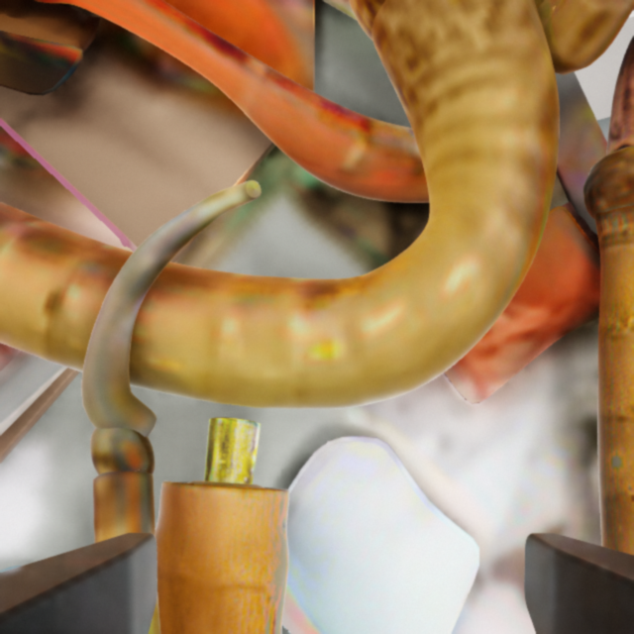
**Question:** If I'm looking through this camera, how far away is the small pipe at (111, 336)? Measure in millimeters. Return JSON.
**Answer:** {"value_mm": 183}

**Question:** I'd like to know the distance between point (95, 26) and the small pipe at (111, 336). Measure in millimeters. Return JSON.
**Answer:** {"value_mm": 174}

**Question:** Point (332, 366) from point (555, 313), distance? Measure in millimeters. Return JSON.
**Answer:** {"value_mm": 113}

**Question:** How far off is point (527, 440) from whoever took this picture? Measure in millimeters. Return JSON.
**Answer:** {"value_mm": 271}

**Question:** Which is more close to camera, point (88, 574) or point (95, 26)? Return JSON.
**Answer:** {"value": "point (88, 574)"}

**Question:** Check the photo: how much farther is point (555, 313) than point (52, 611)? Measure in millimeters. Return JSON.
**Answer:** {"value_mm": 196}

